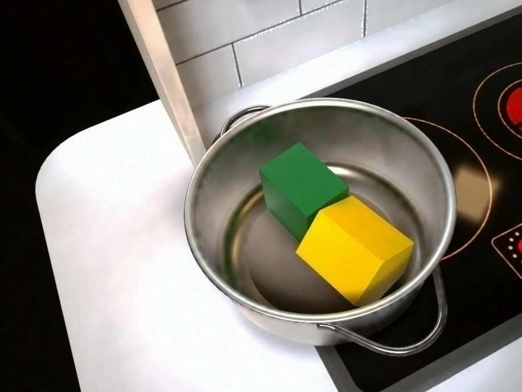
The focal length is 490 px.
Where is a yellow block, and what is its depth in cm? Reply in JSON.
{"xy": [377, 262], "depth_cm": 20.9}
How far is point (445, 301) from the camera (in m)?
0.198
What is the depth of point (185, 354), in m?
0.243
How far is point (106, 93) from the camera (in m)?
1.097
